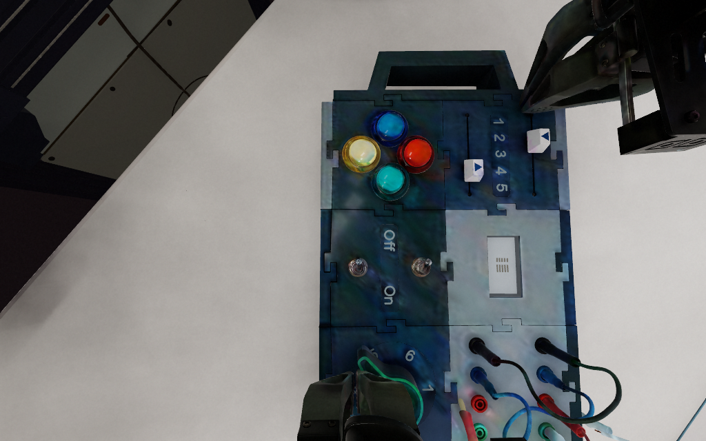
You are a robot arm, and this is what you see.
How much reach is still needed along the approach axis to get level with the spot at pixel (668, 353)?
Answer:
104 mm
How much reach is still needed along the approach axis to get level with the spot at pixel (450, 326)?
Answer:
19 mm
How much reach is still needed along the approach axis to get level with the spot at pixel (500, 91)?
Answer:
16 mm
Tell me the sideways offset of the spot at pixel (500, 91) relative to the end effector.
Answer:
Right 134 mm
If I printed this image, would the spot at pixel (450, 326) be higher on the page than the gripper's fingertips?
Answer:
Yes
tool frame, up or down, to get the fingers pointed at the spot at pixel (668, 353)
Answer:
Down
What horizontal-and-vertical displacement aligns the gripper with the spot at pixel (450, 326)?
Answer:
Right 82 mm and up 34 mm
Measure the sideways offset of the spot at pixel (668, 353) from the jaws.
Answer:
Right 370 mm
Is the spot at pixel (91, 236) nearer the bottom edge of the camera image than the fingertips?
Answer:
No
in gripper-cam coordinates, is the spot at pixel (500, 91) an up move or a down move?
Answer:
Up
